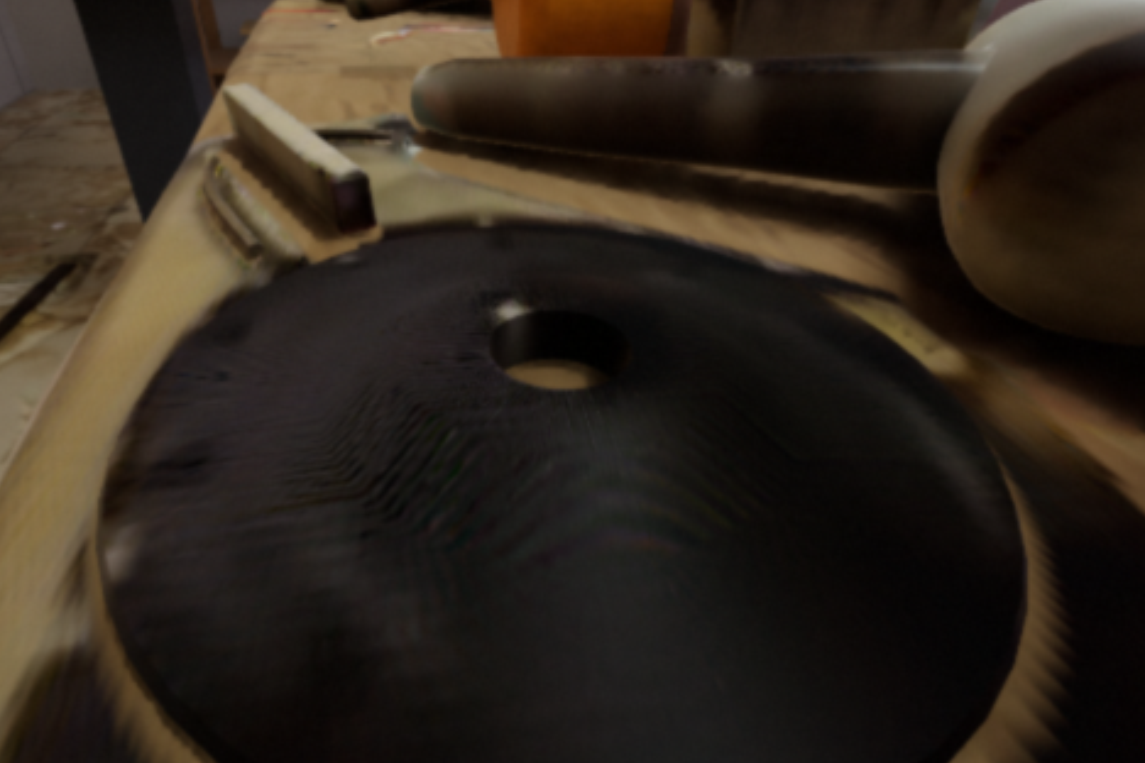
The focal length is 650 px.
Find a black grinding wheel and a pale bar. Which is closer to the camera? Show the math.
Black grinding wheel: at (414, 656), depth ≈ 5.3 cm
Pale bar: at (338, 187), depth ≈ 12.3 cm
Comparison: 5.3 < 12.3
Closer: black grinding wheel
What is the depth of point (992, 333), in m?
0.106
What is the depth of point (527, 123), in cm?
16.3
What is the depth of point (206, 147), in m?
0.174
